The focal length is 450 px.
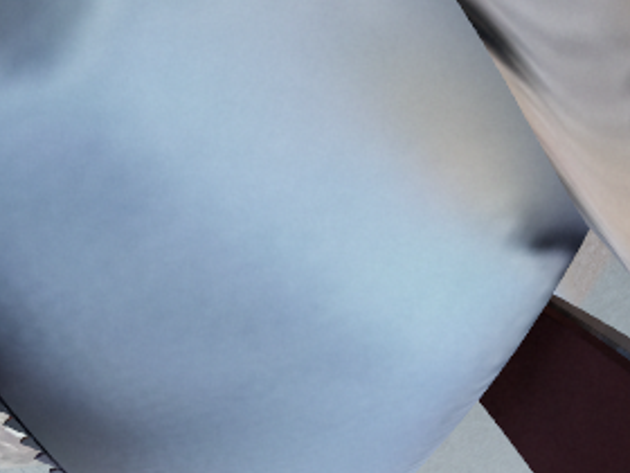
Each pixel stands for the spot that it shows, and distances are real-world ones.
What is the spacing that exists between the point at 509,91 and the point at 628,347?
3.7cm

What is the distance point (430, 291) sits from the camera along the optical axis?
0.053 metres

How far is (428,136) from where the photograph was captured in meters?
0.041

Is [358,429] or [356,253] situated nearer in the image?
[356,253]

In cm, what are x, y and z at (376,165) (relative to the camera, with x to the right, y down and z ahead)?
(0.6, -0.7, 4.3)

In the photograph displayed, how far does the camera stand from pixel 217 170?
0.136ft

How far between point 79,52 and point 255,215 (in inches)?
0.90

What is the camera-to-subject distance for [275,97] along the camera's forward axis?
1.49 inches

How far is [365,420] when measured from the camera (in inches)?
2.73

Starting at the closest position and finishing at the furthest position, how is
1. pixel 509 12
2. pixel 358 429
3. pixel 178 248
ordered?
1. pixel 509 12
2. pixel 178 248
3. pixel 358 429

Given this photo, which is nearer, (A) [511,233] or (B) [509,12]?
(B) [509,12]

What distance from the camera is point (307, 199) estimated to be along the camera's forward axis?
4.4 centimetres

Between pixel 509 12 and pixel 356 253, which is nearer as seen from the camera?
pixel 509 12

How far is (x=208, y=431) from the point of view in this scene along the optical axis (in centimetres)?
6.9

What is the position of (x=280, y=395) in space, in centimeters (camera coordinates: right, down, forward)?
(-0.5, 2.3, 6.3)

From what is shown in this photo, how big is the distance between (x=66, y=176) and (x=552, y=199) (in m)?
0.052

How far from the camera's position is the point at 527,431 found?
0.063m

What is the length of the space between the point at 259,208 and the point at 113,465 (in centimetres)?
6.8

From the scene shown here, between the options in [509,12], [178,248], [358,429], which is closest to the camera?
[509,12]

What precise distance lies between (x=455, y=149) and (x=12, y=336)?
0.061 meters

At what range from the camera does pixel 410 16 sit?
0.113 ft

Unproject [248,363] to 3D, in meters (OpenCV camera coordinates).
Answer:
(-0.009, 0.017, 0.059)
